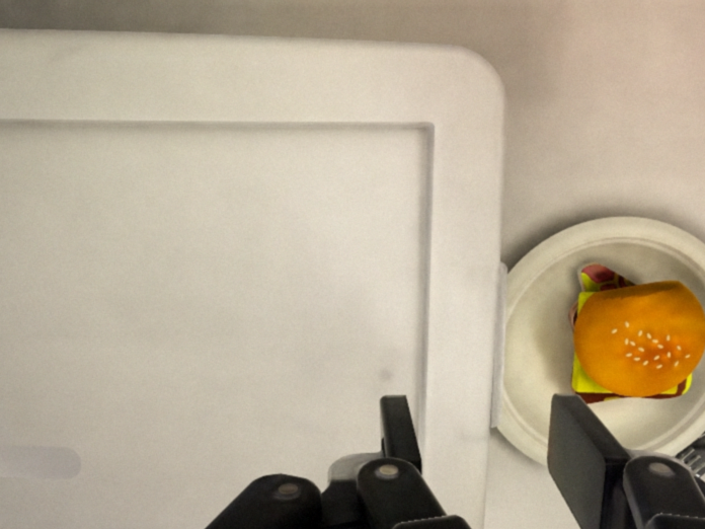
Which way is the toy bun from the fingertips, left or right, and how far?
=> About 12.0 cm right, I think.
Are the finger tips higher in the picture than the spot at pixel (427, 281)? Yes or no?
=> No.
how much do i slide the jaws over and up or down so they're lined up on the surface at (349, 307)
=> Adjust 3.3 cm left and 1.6 cm up.
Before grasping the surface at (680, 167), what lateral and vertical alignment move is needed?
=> Shift 14.8 cm right and 5.5 cm up.
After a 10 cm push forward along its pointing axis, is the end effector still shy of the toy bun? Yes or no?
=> yes
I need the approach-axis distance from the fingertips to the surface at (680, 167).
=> It's 20.6 cm.
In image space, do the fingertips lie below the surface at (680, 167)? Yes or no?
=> Yes.
